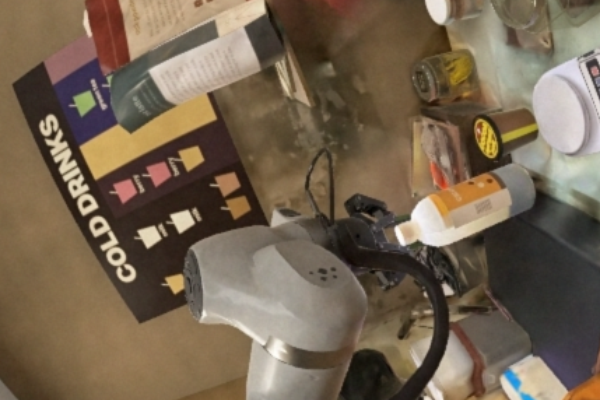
**Question:** Does the white bottle located at (480, 199) have a width larger than 0.05 m?
**Answer:** Yes

**Question:** Guess how far the white bottle located at (480, 199) is from the lens.
**Answer:** 0.549 m

